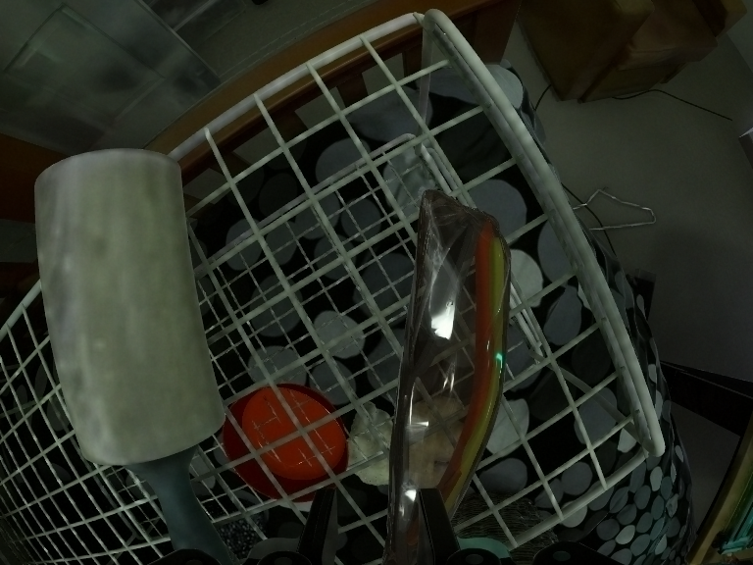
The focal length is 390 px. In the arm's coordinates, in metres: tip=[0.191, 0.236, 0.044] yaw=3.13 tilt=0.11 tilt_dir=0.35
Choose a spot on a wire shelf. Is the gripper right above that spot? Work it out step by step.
Wire shelf: pixel (619, 336)
Spot straight below the gripper: (389, 458)
Offset right in the image: about 0.092 m
Offset up in the image: about 0.053 m
Image right, in the arm's axes = (cos(yaw), sin(yaw)) = (cos(3.13), sin(3.13)) = (-1.000, 0.012)
Image up, in the arm's axes = (-sin(yaw), cos(yaw)) = (-0.012, -1.000)
Move = offset right * image right + offset up * image up = 0.092 * (-1.000, 0.012) + 0.053 * (-0.012, -1.000) = (-0.093, -0.052) m
Target = tip + move = (0.191, 0.236) + (-0.093, -0.052) = (0.098, 0.184) m
Distance to move = sqrt((-0.093)^2 + (-0.052)^2) = 0.107 m
Lined up (within 0.02 m)? 0.107 >= 0.02, so no
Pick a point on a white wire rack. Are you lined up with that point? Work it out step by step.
White wire rack: pixel (424, 162)
Spot straight below the gripper: (389, 458)
Offset right in the image: about 0.019 m
Offset up in the image: about 0.181 m
Image right, in the arm's axes = (cos(yaw), sin(yaw)) = (cos(3.13), sin(3.13)) = (-1.000, 0.012)
Image up, in the arm's axes = (-sin(yaw), cos(yaw)) = (-0.012, -1.000)
Move = offset right * image right + offset up * image up = 0.019 * (-1.000, 0.012) + 0.181 * (-0.012, -1.000) = (-0.021, -0.181) m
Target = tip + move = (0.191, 0.236) + (-0.021, -0.181) = (0.170, 0.055) m
Distance to move = sqrt((-0.021)^2 + (-0.181)^2) = 0.182 m
Lined up (within 0.02 m)? 0.182 >= 0.02, so no
